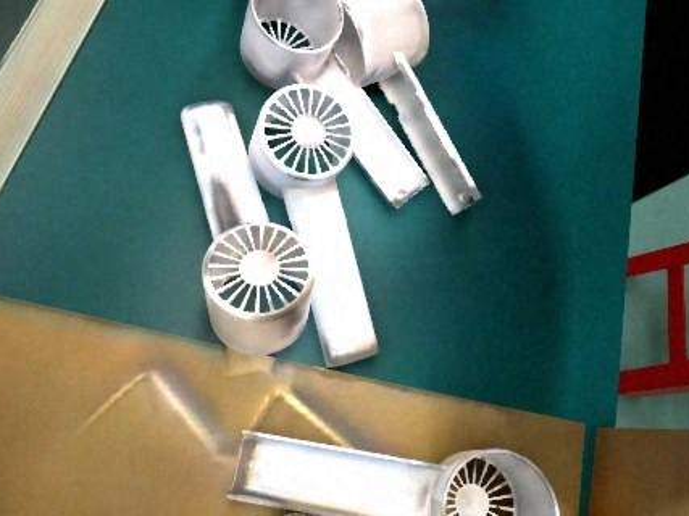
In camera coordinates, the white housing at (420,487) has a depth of 27 cm.
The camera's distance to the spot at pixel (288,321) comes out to 26 cm.
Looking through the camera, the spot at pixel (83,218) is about 30 cm away.
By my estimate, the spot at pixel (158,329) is 29 cm from the camera.
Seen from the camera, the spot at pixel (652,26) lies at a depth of 47 cm.
